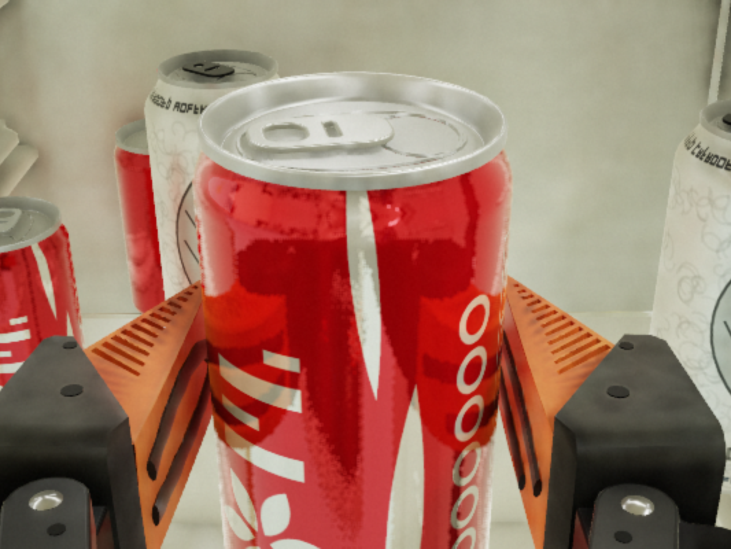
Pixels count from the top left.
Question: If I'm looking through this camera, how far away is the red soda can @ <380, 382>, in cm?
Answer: 16.7

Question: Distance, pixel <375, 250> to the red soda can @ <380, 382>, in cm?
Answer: 2.4

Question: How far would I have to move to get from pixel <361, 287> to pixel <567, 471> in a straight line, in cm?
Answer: 4.1

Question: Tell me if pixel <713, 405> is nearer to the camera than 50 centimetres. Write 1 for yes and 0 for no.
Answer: 1

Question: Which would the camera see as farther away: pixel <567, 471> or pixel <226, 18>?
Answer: pixel <226, 18>

